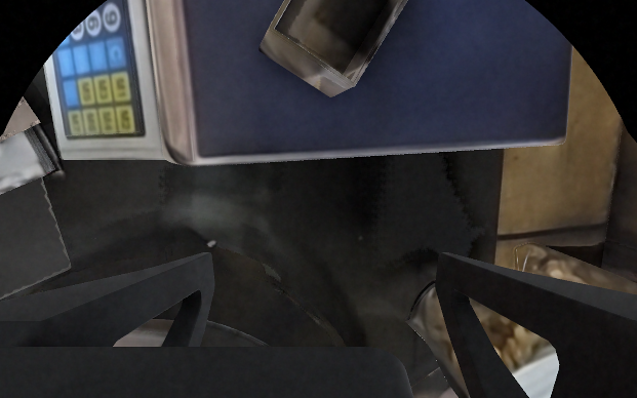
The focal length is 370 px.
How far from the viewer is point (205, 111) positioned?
0.582ft

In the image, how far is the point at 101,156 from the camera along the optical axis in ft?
0.738

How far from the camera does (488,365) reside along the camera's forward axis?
10.2 centimetres

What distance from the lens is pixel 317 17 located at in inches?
7.09

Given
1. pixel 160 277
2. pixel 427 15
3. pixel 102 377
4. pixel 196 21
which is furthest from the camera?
pixel 427 15

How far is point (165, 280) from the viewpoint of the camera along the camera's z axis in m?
0.091

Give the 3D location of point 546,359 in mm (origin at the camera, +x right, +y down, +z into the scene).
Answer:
(168, 118, 274)

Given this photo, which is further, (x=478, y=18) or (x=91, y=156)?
(x=91, y=156)

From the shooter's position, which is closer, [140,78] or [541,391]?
[140,78]

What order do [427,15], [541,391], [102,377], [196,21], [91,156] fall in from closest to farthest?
[102,377] < [196,21] < [427,15] < [91,156] < [541,391]

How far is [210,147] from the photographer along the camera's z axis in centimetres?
18.1

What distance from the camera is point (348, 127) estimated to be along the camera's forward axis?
19.4 cm

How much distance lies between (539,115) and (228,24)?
7.13 inches

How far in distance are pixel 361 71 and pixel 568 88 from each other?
14.3cm

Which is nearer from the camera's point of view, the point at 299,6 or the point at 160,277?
the point at 160,277

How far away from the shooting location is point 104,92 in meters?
0.211

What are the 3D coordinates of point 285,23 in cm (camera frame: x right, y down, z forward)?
(-1.6, -8.4, 17.7)

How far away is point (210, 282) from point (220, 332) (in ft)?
0.225

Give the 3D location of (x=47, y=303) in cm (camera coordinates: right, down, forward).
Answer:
(-4.6, 1.8, 6.2)

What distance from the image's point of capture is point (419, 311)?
35.3 centimetres

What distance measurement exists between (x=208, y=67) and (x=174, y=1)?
0.102ft

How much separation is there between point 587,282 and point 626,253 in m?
0.094

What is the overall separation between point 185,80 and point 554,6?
18.1 cm
